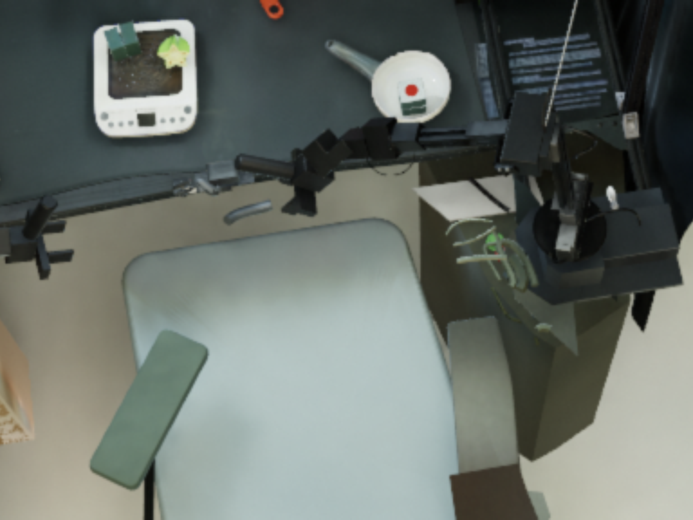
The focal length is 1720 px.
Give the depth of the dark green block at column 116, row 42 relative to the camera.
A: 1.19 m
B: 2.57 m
B
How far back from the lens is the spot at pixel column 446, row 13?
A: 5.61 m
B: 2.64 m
B
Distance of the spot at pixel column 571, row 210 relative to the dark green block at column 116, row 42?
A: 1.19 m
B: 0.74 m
B
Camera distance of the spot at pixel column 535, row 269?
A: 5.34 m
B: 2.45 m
B
